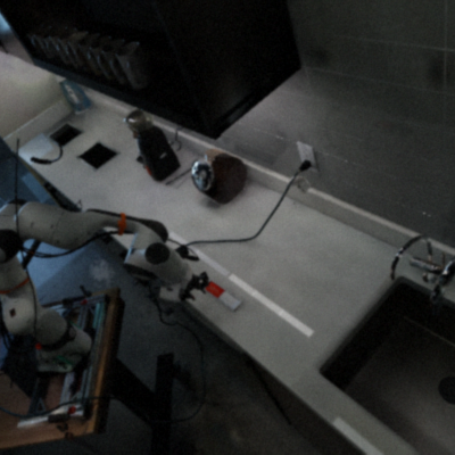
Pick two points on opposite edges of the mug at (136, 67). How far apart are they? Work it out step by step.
True size ≈ 14.2 cm
Edges: (125, 44), (146, 87)
Size in pixels = √((146 − 125)² + (87 − 44)²) = 48 px
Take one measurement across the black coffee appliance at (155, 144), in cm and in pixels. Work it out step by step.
True size ≈ 13.8 cm
Edges: (141, 153), (166, 138)
Size in pixels = √((166 − 141)² + (153 − 138)²) = 29 px
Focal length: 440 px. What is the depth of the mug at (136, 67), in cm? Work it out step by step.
Distance = focal length × true size / size in pixels = 440 × 14.2 / 48 = 130.2 cm
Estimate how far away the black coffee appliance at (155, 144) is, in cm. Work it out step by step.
Distance = focal length × true size / size in pixels = 440 × 13.8 / 29 = 209.4 cm
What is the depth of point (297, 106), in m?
1.381
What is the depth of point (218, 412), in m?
2.200
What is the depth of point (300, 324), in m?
1.400
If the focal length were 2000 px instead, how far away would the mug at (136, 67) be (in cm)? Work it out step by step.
Distance = focal length × true size / size in pixels = 2000 × 14.2 / 48 = 591.7 cm
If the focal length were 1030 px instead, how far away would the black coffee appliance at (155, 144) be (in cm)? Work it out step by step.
Distance = focal length × true size / size in pixels = 1030 × 13.8 / 29 = 490.1 cm
